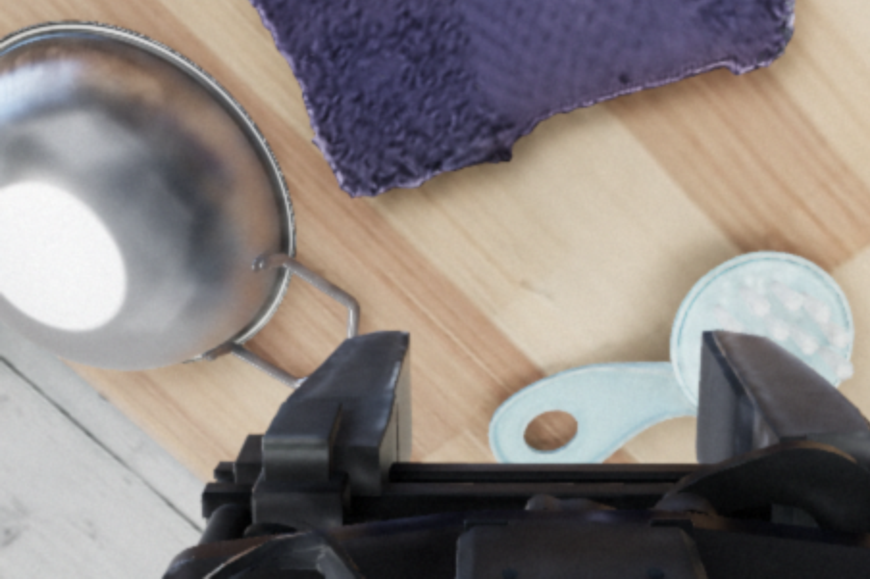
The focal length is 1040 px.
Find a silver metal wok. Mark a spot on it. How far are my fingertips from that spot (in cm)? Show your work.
Where the fingertips would meet: at (549, 387), depth ≈ 19.0 cm
Silver metal wok: at (116, 195), depth ≈ 23.2 cm
Ahead = object depth − fingertip depth = 23.2 − 19.0 = 4.2 cm
Right of the fingertips ≈ -9.5 cm
Down from the fingertips ≈ -3.6 cm
Total distance = √(ahead² + right² + down²) = √(4.2² + (-9.5)² + (-3.6)²) = 11.0 cm
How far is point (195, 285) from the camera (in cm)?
24.4
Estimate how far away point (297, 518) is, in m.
0.138
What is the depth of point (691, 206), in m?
0.233
